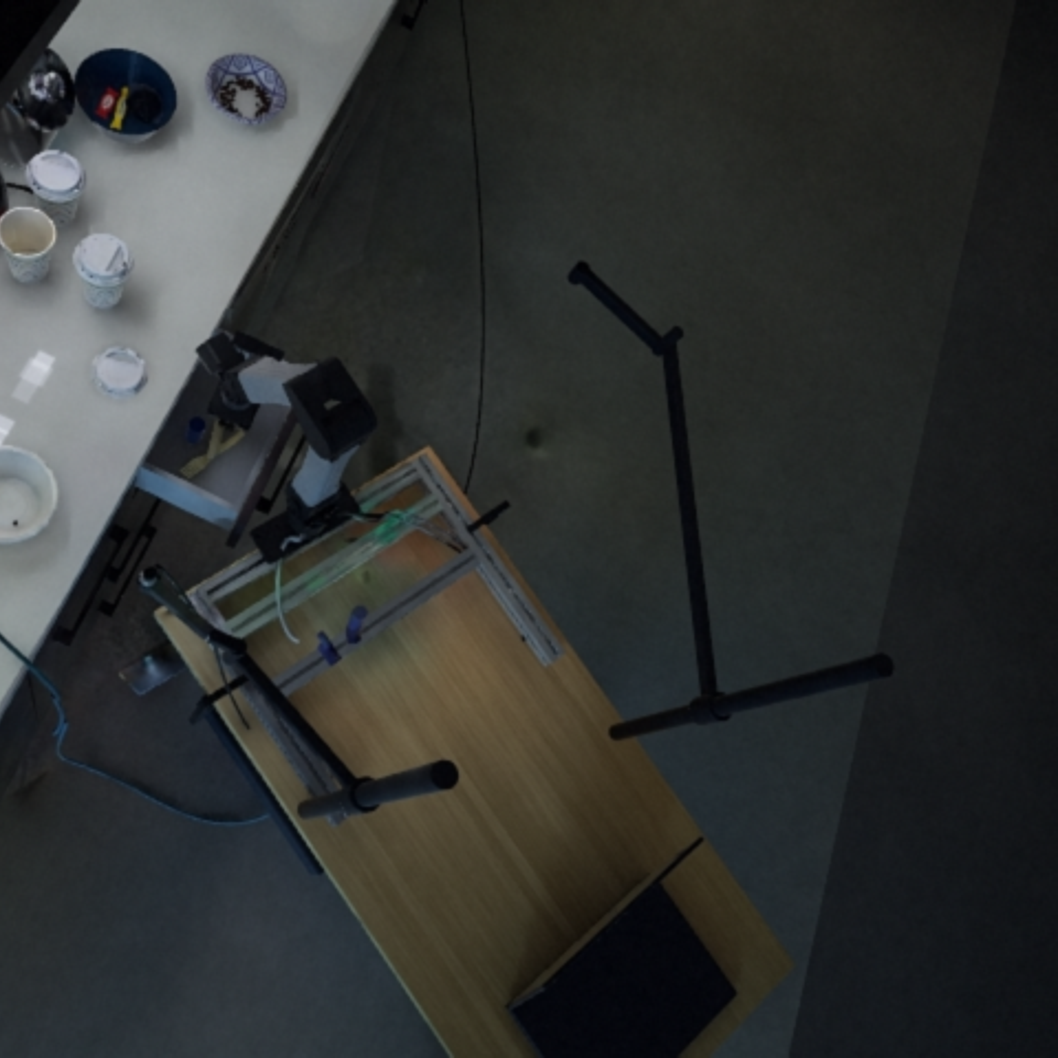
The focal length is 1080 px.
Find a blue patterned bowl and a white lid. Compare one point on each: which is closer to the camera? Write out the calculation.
Blue patterned bowl: at (256, 69), depth ≈ 204.2 cm
White lid: at (98, 263), depth ≈ 172.1 cm
Depths: 172.1 < 204.2
Closer to the camera: white lid
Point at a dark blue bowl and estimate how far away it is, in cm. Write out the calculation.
Pixel: (104, 67)
Opposite edges: (89, 118), (160, 65)
Size in pixels = √((160 − 89)² + (118 − 65)²) = 89 px
Actual size ≈ 16.0 cm
Distance from the camera = focal length × actual size / size in pixels = 1080 × 16.0 / 89 = 194.2 cm
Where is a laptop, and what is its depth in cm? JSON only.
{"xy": [587, 1001], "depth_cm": 184.4}
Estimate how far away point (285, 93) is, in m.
2.030
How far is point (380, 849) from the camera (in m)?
1.833
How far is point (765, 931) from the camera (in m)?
2.007
